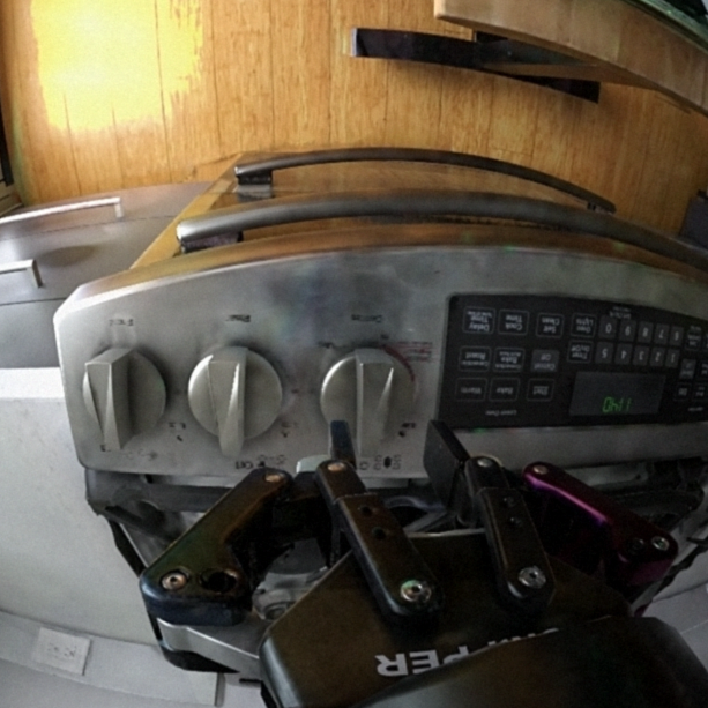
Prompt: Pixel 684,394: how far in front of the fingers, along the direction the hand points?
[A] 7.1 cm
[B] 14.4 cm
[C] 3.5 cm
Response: [A]

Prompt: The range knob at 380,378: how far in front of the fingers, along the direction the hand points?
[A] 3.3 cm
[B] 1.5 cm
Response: [A]

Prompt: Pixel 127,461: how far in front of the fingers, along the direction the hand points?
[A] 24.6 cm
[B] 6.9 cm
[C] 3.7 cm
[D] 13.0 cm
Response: [B]

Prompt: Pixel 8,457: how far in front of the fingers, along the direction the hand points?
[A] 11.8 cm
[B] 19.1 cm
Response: [A]

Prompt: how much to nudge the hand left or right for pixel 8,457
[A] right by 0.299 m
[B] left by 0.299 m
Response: [B]

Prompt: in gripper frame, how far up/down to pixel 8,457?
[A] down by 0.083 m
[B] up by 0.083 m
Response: [A]

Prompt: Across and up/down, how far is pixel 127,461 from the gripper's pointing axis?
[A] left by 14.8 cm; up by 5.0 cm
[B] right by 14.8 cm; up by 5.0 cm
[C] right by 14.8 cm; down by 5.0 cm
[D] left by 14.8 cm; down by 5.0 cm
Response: [D]

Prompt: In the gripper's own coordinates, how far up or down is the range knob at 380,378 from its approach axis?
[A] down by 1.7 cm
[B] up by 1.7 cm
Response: [B]

